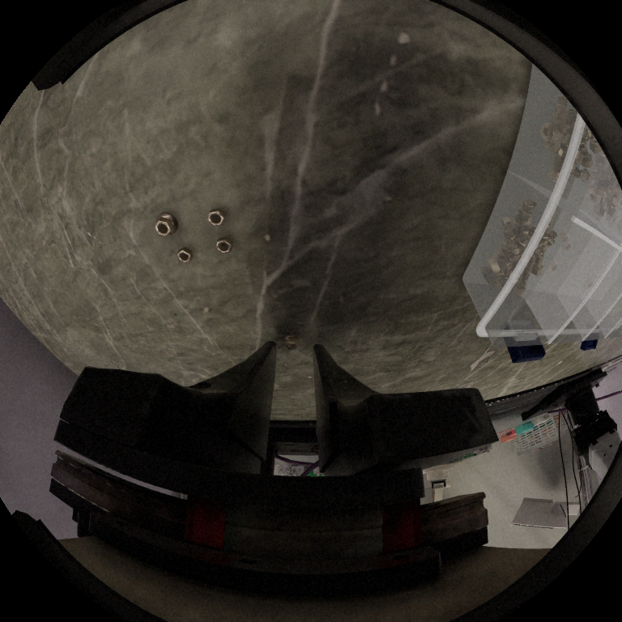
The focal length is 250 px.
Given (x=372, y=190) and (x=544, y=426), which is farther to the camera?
(x=544, y=426)

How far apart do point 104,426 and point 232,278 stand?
3.92 inches

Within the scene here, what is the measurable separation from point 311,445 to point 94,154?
34.4 cm

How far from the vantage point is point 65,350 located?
193mm

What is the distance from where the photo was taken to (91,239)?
9.5cm

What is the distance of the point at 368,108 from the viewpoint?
6.2cm

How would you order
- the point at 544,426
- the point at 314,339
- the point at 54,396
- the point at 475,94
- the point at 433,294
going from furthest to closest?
1. the point at 544,426
2. the point at 54,396
3. the point at 314,339
4. the point at 433,294
5. the point at 475,94

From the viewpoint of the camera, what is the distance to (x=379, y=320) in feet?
0.47

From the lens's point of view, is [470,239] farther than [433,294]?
No

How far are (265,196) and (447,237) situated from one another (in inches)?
3.19

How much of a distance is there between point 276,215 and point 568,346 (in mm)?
329

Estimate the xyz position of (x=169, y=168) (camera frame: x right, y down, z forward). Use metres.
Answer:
(-0.055, -0.056, 0.076)

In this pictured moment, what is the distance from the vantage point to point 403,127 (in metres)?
0.07

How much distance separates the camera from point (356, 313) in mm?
138

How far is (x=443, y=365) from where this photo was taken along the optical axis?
18.5 cm

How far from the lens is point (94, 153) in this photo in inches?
2.48

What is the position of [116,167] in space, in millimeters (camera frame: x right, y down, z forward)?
(-83, -61, 70)
